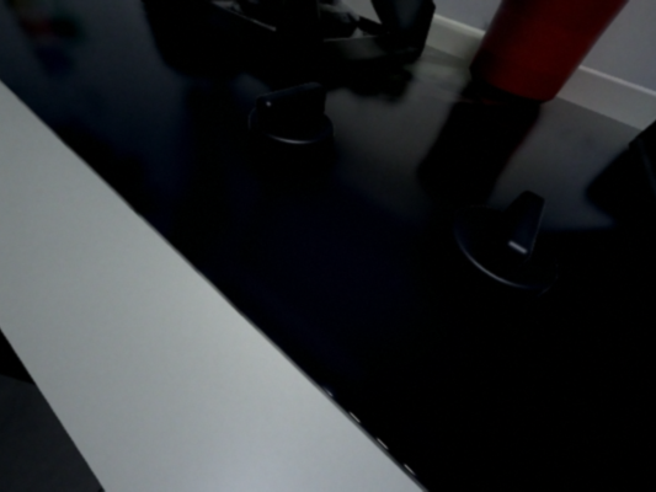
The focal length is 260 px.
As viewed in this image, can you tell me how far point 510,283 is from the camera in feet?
0.280

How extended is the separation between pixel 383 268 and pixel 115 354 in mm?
87

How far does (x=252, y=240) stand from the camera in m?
0.099

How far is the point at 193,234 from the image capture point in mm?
98

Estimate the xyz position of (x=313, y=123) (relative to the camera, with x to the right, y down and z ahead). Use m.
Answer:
(-0.007, -0.064, 0.135)

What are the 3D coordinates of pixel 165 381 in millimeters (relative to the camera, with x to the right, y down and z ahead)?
(-44, 37, 73)

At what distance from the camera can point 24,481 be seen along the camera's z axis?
609mm

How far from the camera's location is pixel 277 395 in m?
0.073

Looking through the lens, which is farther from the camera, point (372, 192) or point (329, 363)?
point (372, 192)

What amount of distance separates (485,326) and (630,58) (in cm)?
43.3

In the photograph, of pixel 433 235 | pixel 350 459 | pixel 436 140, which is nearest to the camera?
pixel 350 459

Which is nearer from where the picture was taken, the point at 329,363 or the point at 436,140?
the point at 329,363

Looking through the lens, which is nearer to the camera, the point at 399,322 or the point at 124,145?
the point at 399,322

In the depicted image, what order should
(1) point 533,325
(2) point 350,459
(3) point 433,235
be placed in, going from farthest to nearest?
(3) point 433,235 > (1) point 533,325 > (2) point 350,459

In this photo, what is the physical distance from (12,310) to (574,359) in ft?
0.584

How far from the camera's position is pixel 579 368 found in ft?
0.274

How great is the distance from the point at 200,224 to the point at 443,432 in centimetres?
10.4

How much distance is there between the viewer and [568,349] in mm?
87

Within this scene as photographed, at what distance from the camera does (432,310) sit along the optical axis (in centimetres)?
9.0

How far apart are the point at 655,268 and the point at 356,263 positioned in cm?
15.3

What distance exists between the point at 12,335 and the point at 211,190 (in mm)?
71

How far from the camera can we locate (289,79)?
199 millimetres

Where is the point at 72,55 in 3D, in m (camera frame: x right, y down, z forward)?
(-0.161, -0.120, 0.173)
